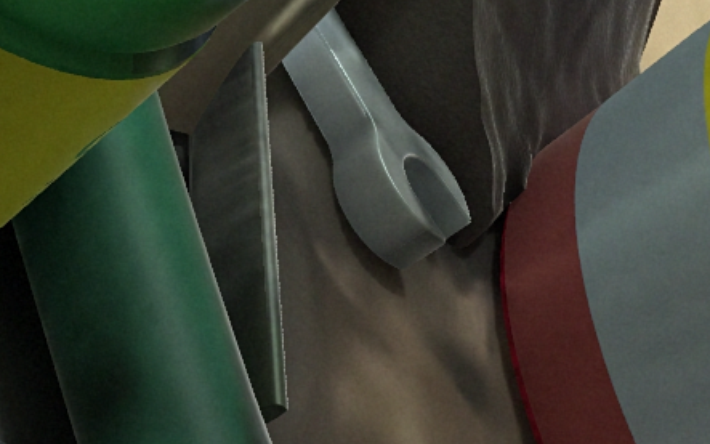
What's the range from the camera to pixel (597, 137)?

42.0 cm

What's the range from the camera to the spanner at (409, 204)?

37.9 cm

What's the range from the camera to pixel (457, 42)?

41.1 cm

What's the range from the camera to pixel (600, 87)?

48.9 cm

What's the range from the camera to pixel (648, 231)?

38.5 cm

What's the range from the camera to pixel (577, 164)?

41.8 cm

